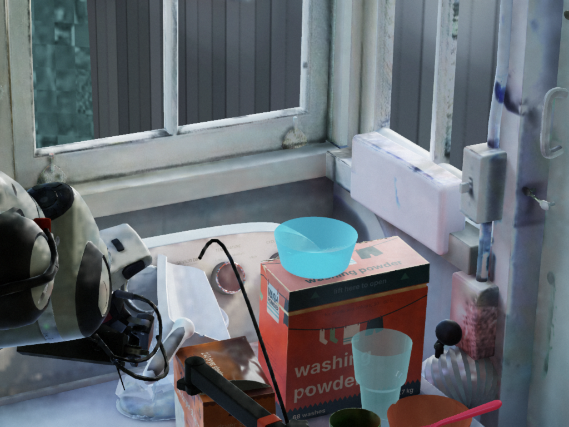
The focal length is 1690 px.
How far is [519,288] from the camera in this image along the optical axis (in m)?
2.569

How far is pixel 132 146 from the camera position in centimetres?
282.9

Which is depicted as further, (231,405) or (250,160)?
(250,160)

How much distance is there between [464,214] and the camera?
254.5 centimetres

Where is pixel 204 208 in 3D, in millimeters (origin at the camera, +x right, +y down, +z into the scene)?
(-138, -8, 2917)

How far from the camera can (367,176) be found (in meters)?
2.804

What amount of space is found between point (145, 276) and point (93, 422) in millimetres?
255

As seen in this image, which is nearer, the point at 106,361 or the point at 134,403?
the point at 106,361

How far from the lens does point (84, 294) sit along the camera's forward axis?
1.900m

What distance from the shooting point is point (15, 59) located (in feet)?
8.764

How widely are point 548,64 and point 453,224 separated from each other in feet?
1.073

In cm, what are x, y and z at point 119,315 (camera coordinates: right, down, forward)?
(-20.6, 12.7, 210.4)

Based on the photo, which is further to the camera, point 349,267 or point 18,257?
point 349,267

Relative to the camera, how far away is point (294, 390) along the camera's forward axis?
2.416m

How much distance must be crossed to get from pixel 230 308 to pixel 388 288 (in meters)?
0.328

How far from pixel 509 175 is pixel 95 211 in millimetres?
710

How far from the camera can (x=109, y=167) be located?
111.13 inches
